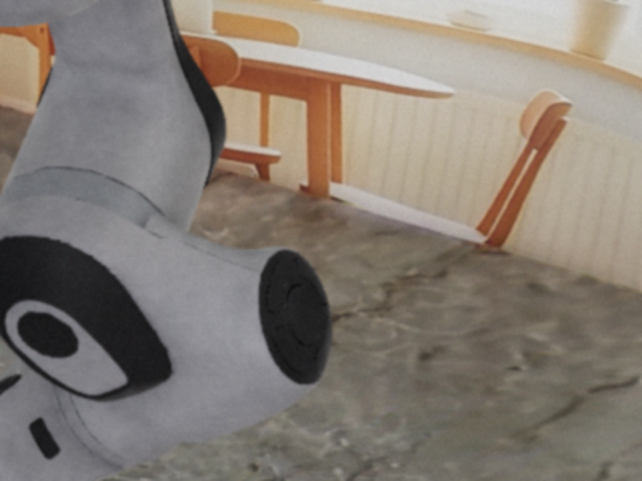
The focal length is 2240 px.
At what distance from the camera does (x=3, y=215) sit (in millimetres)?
1096

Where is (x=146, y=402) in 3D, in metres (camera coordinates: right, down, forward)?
(-0.089, 0.082, 1.136)

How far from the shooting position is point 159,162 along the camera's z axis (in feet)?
3.676

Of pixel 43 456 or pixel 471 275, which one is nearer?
pixel 43 456

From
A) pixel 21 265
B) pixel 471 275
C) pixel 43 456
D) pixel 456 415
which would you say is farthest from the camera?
pixel 471 275

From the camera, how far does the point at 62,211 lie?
1.081 metres

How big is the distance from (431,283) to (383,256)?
0.044m

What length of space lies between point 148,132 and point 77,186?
54 mm

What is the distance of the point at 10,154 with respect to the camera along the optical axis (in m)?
1.677

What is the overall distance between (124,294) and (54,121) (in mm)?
107

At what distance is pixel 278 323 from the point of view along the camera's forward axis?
43.35 inches

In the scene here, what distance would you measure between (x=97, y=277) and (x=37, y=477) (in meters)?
0.140

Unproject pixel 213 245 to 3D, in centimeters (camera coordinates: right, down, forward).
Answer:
(-5.3, 0.2, 110.8)

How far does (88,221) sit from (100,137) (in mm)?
54

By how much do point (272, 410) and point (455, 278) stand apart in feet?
1.681

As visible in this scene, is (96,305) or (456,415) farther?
(456,415)

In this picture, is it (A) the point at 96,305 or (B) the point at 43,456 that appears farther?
(B) the point at 43,456

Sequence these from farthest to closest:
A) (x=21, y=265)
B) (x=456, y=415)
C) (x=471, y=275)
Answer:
1. (x=471, y=275)
2. (x=456, y=415)
3. (x=21, y=265)

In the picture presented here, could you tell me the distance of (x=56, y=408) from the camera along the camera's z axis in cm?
117.0

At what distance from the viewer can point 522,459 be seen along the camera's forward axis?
4.792ft

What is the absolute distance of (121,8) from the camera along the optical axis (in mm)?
1085

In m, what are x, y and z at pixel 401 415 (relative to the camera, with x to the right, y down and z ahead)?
(0.053, 0.116, 1.481)

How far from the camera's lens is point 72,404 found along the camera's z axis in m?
1.164
